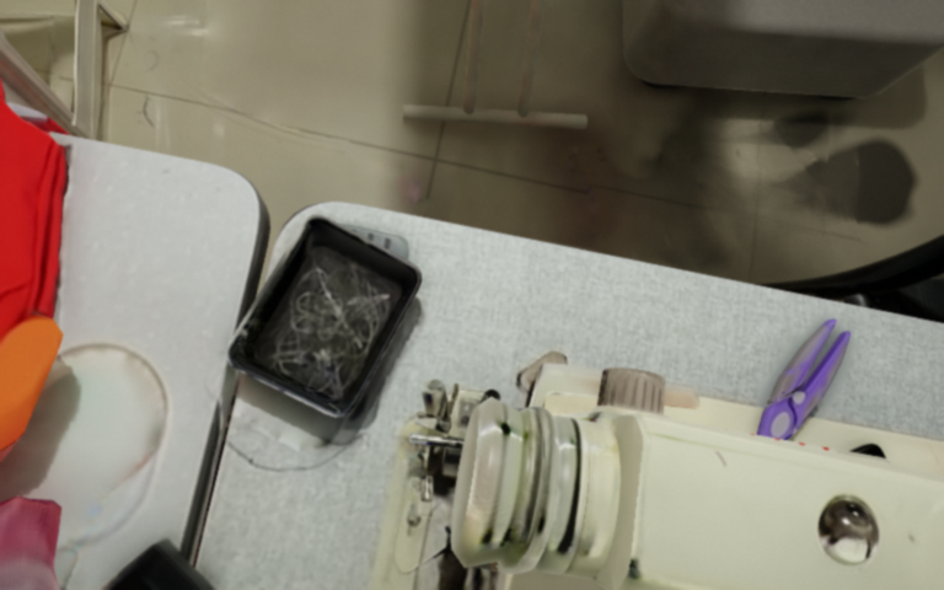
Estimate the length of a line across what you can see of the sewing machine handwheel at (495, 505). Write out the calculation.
Physical size ≈ 7.2 cm
Opposite edges: (486, 562), (512, 408)
Size in pixels = √((512 - 486)² + (562 - 408)²) = 156 px
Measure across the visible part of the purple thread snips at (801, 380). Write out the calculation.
Physical size ≈ 3.4 cm
Opposite edges: (784, 368), (823, 396)
Size in pixels = √((823 - 784)² + (396 - 368)²) = 48 px
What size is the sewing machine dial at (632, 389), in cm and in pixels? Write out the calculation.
Physical size ≈ 3.5 cm
Opposite edges: (600, 385), (664, 393)
Size in pixels = √((664 - 600)² + (393 - 385)²) = 64 px
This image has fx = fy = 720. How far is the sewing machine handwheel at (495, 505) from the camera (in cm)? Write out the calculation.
Distance = focal length × physical size / size in pixels = 720 × 7.2 / 156 = 33.2 cm
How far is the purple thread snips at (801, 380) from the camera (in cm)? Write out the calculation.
Distance = focal length × physical size / size in pixels = 720 × 3.4 / 48 = 51.0 cm
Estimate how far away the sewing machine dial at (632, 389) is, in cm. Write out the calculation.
Distance = focal length × physical size / size in pixels = 720 × 3.5 / 64 = 39.4 cm
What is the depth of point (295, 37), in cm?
132.8
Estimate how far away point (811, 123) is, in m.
1.406
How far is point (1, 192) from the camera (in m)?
0.454
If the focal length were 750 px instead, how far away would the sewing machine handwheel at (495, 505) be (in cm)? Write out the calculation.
Distance = focal length × physical size / size in pixels = 750 × 7.2 / 156 = 34.6 cm
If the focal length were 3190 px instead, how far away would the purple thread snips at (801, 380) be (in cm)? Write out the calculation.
Distance = focal length × physical size / size in pixels = 3190 × 3.4 / 48 = 226.0 cm
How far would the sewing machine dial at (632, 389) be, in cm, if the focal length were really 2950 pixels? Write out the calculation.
Distance = focal length × physical size / size in pixels = 2950 × 3.5 / 64 = 161.3 cm
